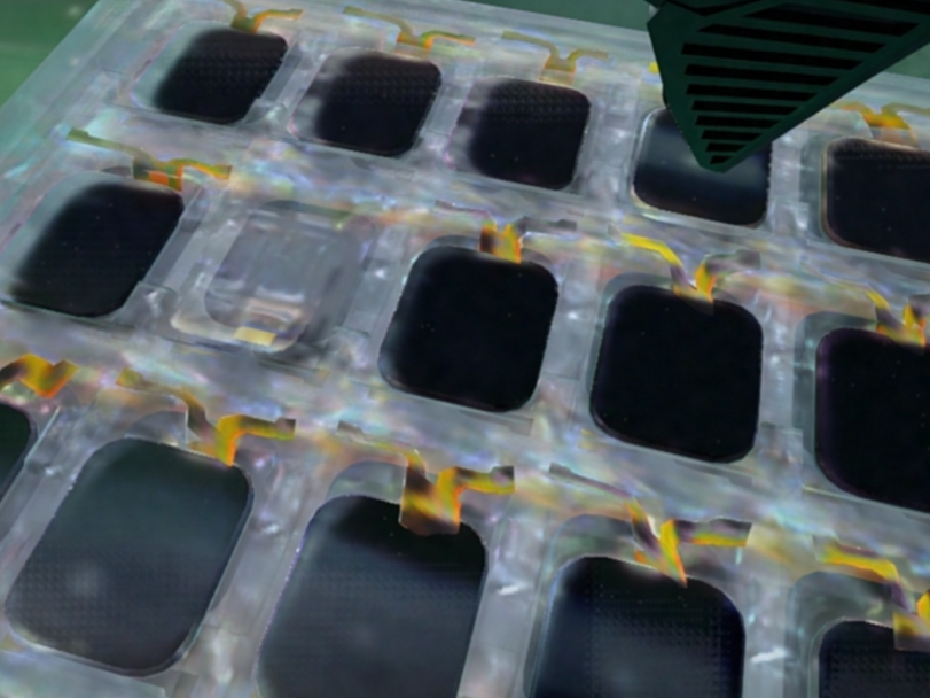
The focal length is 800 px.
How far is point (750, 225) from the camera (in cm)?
20.5
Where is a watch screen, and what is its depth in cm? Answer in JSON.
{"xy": [139, 516], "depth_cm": 15.7}
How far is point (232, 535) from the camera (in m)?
0.155
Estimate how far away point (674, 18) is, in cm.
8.5
